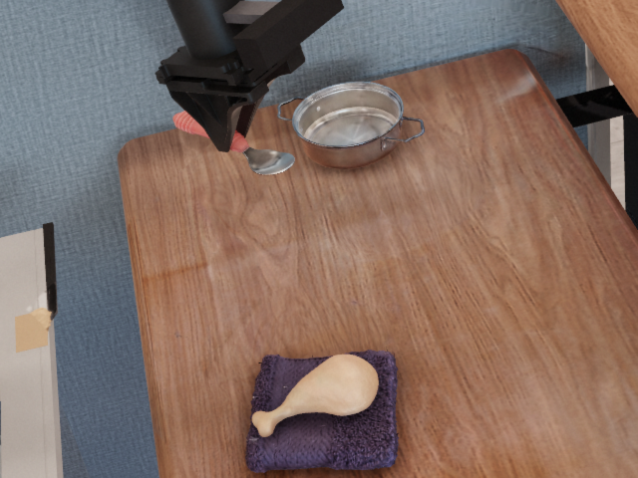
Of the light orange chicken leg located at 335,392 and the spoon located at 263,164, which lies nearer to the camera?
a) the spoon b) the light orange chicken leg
b
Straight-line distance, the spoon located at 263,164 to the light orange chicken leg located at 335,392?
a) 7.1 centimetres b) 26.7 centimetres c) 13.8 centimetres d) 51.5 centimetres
b
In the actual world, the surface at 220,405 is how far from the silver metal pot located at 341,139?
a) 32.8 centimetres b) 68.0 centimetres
a
